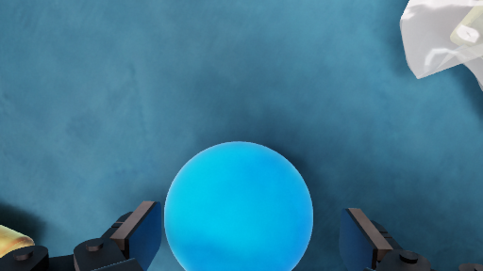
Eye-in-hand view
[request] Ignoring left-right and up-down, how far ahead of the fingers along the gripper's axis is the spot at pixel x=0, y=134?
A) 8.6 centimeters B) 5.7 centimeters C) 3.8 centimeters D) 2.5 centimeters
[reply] D
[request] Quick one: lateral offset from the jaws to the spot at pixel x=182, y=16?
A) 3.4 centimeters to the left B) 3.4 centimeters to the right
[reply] A
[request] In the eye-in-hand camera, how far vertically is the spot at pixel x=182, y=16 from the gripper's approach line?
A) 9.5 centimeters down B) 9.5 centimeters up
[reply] B
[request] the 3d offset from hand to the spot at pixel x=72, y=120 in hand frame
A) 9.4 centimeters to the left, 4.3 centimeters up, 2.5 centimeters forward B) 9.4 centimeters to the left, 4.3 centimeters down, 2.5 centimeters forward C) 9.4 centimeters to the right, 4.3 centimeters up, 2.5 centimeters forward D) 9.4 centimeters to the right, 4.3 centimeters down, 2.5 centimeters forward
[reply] A
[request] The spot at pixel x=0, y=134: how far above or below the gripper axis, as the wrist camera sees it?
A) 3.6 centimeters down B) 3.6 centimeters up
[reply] B
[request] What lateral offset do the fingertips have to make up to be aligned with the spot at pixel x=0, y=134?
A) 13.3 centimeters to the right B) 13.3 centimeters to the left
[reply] B
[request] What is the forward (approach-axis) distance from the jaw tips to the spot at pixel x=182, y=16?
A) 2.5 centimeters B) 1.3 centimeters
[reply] A
